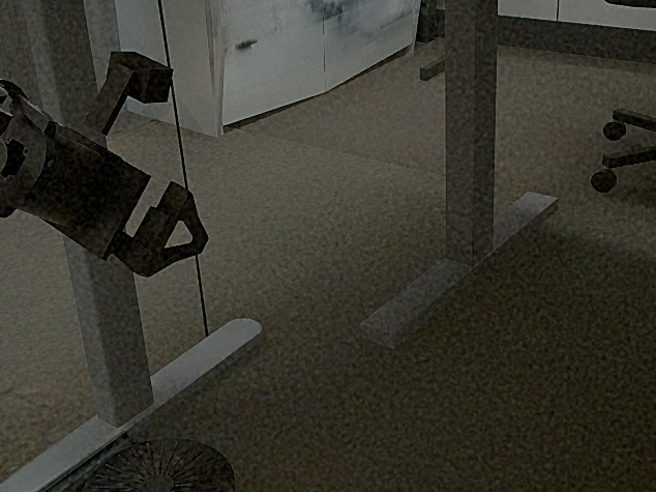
Query: Give me the range from the camera to the spot at pixel (411, 146).
(a) 2.46 meters
(b) 1.23 meters
Result: (a)
Query: Find the distance between the spot at pixel (228, 212) and the camera.
(a) 2.16 meters
(b) 3.72 meters
(c) 6.41 meters
(d) 1.26 meters
Result: (a)
Query: depth of the spot at pixel (338, 152)
(a) 2.45 meters
(b) 1.42 meters
Result: (a)
